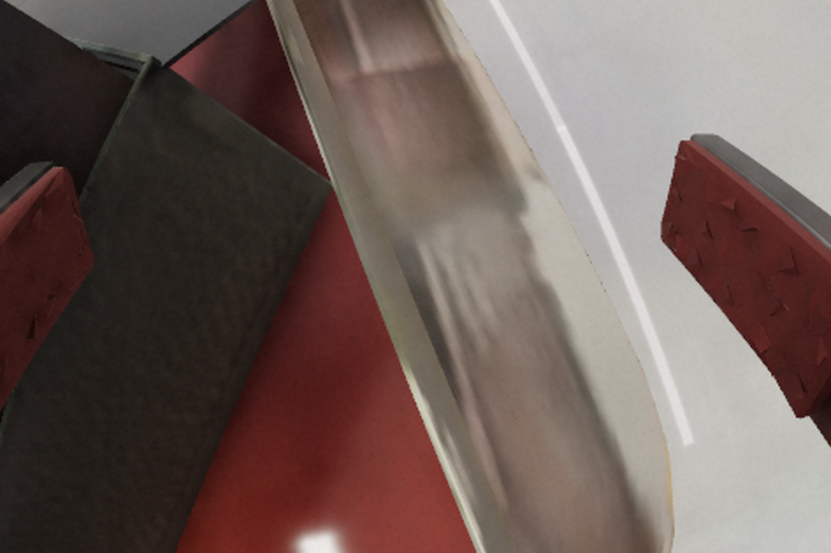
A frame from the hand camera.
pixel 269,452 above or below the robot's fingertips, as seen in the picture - Below
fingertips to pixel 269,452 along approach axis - 25 millimeters
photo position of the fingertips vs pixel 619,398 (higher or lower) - Higher
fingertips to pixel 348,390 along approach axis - 31 millimeters
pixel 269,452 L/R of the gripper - Left
